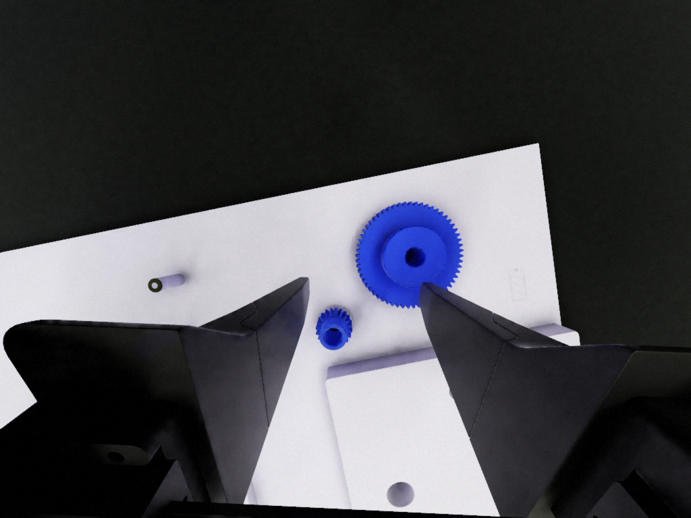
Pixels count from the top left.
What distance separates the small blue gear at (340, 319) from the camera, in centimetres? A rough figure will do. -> ~14 centimetres.
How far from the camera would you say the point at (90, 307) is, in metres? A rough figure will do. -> ~0.15 metres.
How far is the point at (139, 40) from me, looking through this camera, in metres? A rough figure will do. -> ~0.14 metres.
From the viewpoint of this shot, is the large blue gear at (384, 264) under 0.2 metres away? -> Yes.
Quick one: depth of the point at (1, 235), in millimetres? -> ~149 millimetres.
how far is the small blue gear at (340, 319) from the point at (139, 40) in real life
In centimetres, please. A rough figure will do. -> ~21 centimetres.
